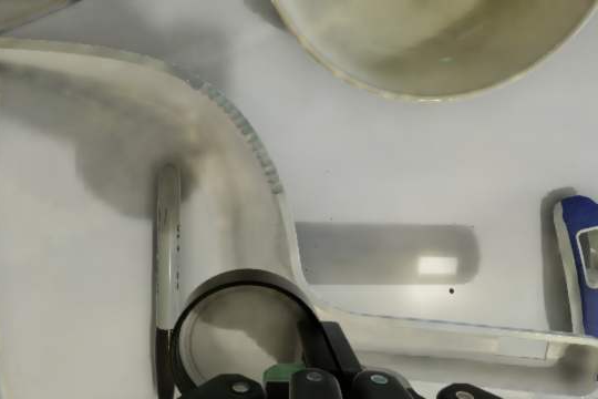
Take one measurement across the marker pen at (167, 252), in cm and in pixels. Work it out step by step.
Physical span: about 8.8 cm
Endpoints: (167, 330), (169, 162)
Span in pixels = sqrt((169 - 167)^2 + (330 - 162)^2) = 168 px
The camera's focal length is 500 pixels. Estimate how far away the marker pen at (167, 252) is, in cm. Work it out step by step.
Distance = focal length * physical span / span in pixels = 500 * 8.8 / 168 = 26.2 cm
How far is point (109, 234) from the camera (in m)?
0.26
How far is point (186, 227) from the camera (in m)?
0.26
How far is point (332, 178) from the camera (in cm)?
25.7
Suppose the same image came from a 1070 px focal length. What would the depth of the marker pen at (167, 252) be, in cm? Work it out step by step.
Distance = focal length * physical span / span in pixels = 1070 * 8.8 / 168 = 56.0 cm
